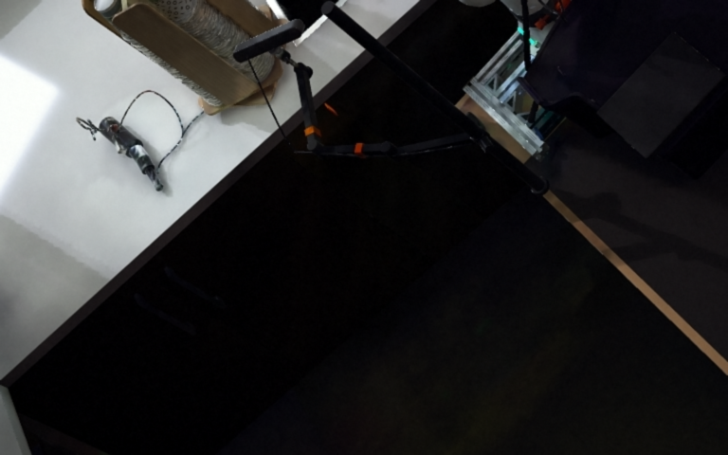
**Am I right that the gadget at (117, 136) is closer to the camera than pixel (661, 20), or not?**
No.

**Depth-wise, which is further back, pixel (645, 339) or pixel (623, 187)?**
pixel (645, 339)

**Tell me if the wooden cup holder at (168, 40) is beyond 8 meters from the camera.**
No.

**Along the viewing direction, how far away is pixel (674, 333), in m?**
4.73

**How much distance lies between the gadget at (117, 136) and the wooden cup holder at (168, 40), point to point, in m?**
0.44

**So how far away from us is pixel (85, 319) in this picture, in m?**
4.67

